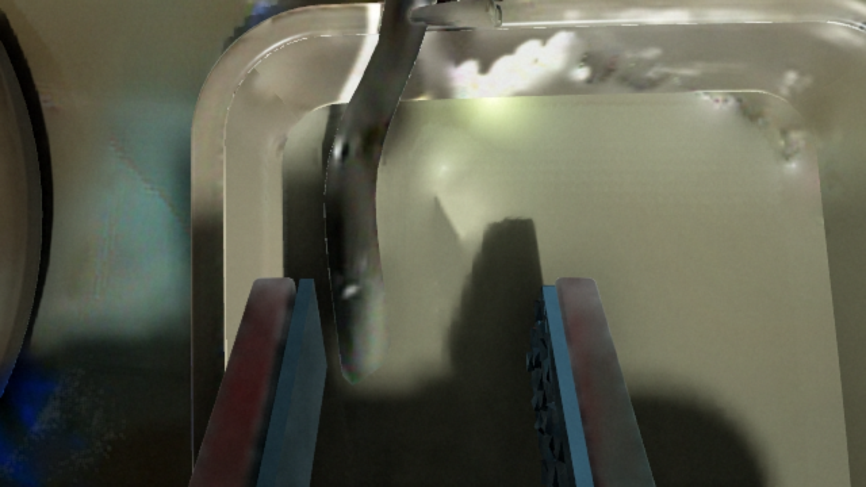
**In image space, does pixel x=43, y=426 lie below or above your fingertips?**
In the 2D image, pixel x=43, y=426 is below the fingertips.

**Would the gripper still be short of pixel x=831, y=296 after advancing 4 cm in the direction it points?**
No

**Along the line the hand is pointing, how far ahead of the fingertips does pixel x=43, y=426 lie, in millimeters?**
Pixel x=43, y=426: 9 mm.

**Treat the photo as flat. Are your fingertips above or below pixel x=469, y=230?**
The fingertips appear below pixel x=469, y=230 in the photo.

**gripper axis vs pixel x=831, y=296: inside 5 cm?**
No

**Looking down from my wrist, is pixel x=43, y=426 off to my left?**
Yes

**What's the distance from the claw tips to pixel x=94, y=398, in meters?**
It measures 0.078 m.

